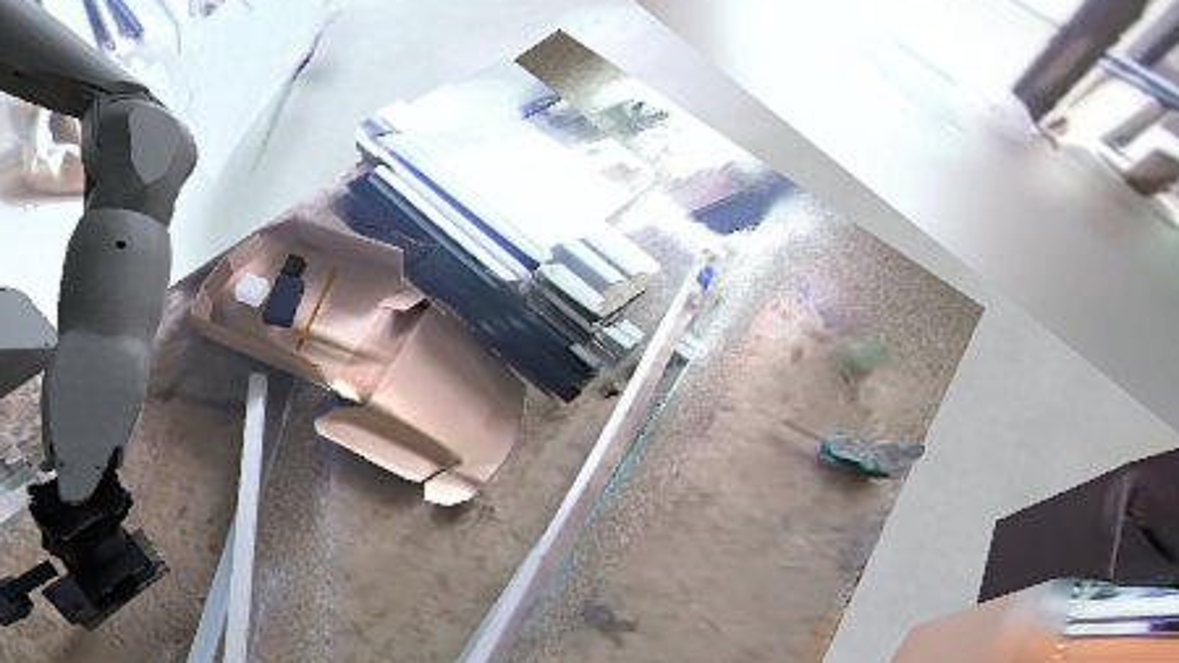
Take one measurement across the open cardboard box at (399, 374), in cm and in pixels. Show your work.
Physical size ≈ 60.0 cm
Edges: (242, 241), (502, 461)
Size in pixels = √((502 − 242)² + (461 − 241)²) = 341 px
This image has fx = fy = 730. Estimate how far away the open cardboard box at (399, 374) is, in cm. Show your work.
Depth = focal length × physical size ÷ size in pixels = 730 × 60.0 ÷ 341 = 128.4 cm
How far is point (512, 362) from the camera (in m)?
1.290
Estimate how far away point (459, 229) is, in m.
1.406
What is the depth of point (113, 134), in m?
0.849
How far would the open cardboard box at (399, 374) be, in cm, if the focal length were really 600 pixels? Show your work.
Depth = focal length × physical size ÷ size in pixels = 600 × 60.0 ÷ 341 = 105.6 cm
